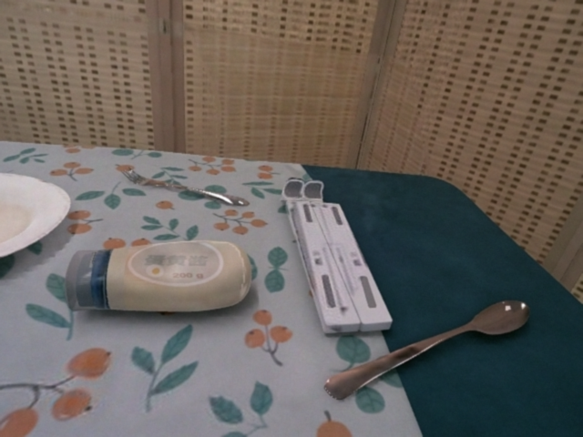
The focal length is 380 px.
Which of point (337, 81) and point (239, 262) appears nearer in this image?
point (239, 262)

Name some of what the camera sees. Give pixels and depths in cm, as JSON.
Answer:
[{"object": "metal spoon", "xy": [345, 385], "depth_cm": 28.7}, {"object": "silver fork", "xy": [237, 200], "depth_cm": 51.5}, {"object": "cream squeeze bottle", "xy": [131, 281], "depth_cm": 30.5}]

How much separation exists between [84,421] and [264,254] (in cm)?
22.7

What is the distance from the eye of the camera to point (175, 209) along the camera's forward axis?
0.49 metres

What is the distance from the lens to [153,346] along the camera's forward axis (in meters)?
0.30

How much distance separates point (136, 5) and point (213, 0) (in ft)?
0.43

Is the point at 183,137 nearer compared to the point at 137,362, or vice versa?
the point at 137,362

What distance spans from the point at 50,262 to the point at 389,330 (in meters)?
0.33

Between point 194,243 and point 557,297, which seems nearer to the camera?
point 194,243

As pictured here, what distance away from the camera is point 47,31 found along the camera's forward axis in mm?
672

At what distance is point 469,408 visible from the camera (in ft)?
0.95

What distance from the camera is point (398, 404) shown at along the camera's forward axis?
28.3cm

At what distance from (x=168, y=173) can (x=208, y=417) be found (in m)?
0.40

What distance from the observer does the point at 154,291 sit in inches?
12.10

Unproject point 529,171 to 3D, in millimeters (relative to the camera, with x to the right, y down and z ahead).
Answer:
(437, -86, 702)

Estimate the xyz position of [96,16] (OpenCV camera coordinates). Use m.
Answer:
(-0.336, -0.347, 0.658)

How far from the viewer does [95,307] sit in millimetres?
312

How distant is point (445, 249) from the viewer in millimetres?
483
